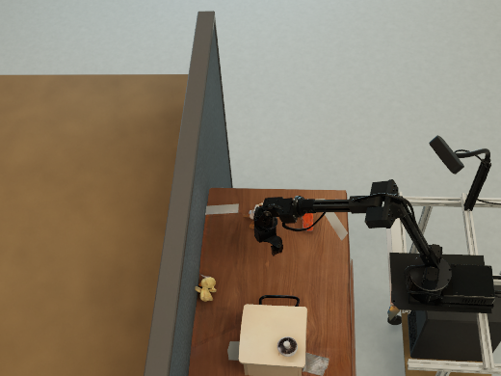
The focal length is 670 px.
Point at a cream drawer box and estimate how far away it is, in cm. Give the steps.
Position in the image: (256, 351)
Edges: (239, 340), (306, 343)
Span in pixels = sqrt((306 - 239)^2 + (343 - 340)^2) = 67 px
True span: about 15.3 cm
Depth = focal length * true span / span in pixels = 670 * 15.3 / 67 = 153.0 cm
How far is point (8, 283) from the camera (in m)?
1.905
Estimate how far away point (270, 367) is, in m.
1.560
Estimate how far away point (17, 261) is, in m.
1.943
